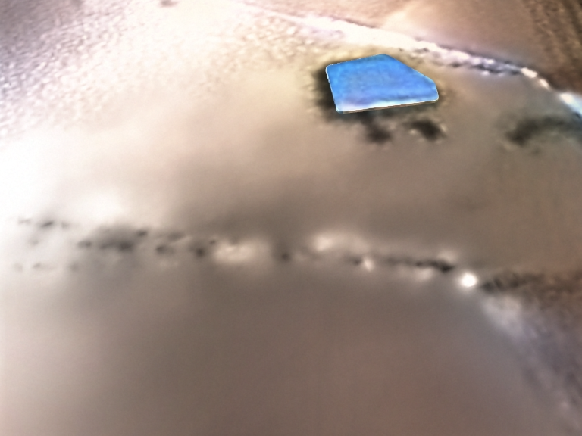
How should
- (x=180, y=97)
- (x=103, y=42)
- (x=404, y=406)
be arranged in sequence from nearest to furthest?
(x=404, y=406), (x=180, y=97), (x=103, y=42)

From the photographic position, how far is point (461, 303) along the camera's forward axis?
0.571 feet

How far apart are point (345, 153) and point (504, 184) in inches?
2.32

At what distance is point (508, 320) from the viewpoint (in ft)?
0.558

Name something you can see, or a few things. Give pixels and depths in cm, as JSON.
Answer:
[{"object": "small blue scrap", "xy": [391, 78], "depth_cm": 22.0}]

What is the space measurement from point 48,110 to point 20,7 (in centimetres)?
7.5

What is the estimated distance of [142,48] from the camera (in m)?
0.245

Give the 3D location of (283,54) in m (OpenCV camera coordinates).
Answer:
(-0.003, -0.072, 0.236)

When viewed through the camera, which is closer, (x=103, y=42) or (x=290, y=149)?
(x=290, y=149)

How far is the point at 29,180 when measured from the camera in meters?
0.214

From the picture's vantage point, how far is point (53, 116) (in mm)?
229

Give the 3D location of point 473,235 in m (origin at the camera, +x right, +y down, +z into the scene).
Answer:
(0.063, 0.006, 0.185)

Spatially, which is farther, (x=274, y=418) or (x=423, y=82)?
(x=423, y=82)

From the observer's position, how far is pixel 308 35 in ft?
0.786

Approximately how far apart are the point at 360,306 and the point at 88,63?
0.165 meters

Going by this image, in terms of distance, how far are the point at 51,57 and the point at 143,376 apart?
159 mm

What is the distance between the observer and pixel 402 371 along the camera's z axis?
0.542ft

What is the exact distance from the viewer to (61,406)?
0.555 ft
